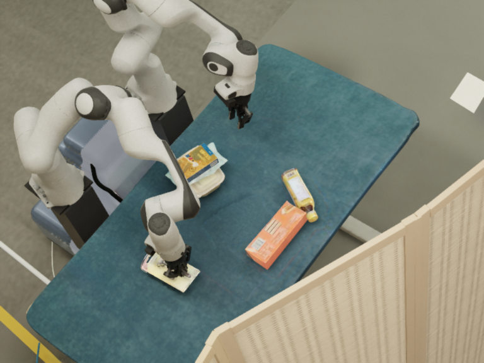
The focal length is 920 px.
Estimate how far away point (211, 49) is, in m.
2.97
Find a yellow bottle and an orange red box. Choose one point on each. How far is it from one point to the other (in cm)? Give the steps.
Yellow bottle: pixel (300, 193), depth ≈ 313.9 cm
Orange red box: pixel (280, 228), depth ≈ 309.5 cm
Offset in the image plane ≈ 13.4 cm
Depth offset = 313.9 - 309.5 = 4.4 cm
Total distance = √(offset in the image plane² + depth offset²) = √(13.4² + 4.4²) = 14.1 cm
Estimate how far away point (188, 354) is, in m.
2.97
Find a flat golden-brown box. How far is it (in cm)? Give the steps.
Pixel: (193, 170)
Opposite edges: (190, 151), (204, 172)
Span in pixels = √((204 - 190)² + (172 - 151)²) = 25 px
Actual span ≈ 9.1 cm
Distance = focal length · actual span / span in pixels = 920 · 9.1 / 25 = 334.9 cm
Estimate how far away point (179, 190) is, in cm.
285.4
